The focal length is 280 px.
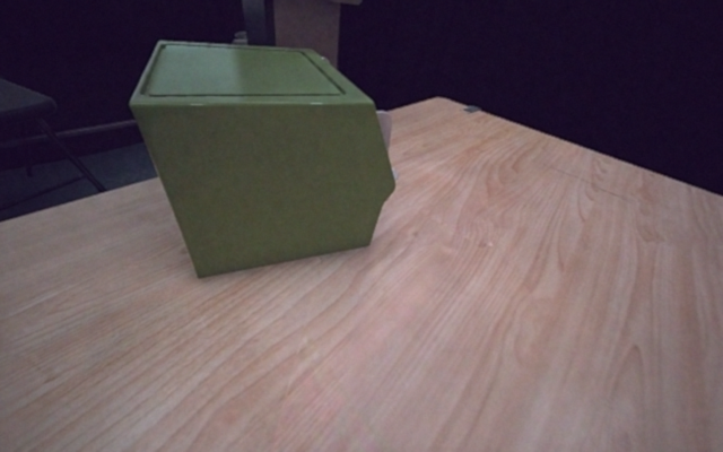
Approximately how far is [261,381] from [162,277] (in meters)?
0.111

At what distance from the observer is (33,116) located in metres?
0.739

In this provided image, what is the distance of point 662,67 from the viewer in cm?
108.2

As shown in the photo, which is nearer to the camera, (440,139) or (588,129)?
(440,139)

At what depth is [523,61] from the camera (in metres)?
1.343

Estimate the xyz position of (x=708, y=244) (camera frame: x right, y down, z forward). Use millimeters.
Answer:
(405, 22, 331)

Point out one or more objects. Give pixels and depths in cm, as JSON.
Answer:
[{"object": "green storage box", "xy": [323, 177], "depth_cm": 19.2}]

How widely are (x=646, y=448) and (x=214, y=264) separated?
0.291m

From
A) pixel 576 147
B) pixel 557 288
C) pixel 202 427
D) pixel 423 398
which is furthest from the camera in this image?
pixel 576 147

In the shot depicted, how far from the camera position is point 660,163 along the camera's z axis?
1.162 metres

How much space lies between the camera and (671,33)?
1018mm

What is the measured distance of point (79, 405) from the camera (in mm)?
145

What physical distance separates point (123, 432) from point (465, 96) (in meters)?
1.731

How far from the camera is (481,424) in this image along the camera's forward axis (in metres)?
0.161

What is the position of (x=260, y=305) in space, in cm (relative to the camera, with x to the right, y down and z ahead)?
(-7.1, 5.6, 20.0)

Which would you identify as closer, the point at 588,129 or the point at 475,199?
the point at 475,199

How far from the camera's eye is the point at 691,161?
111.1 centimetres
